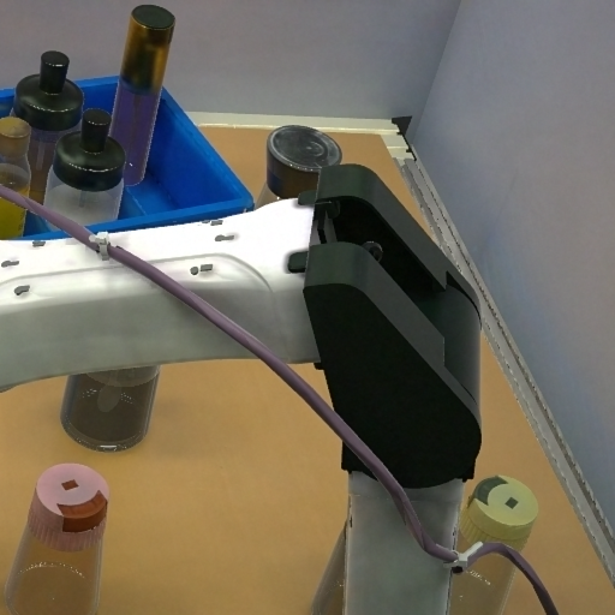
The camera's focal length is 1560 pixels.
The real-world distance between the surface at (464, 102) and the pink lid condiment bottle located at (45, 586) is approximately 74 centimeters.
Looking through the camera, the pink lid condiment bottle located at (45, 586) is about 100 centimeters away.
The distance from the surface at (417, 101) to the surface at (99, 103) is 38 centimeters.
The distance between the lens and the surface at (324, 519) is 116 centimeters.
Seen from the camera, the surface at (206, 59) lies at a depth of 152 centimeters.
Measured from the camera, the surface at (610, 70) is 129 centimeters away.
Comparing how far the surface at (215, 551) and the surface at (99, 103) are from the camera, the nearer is the surface at (215, 551).
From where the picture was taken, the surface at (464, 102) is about 154 centimeters away.
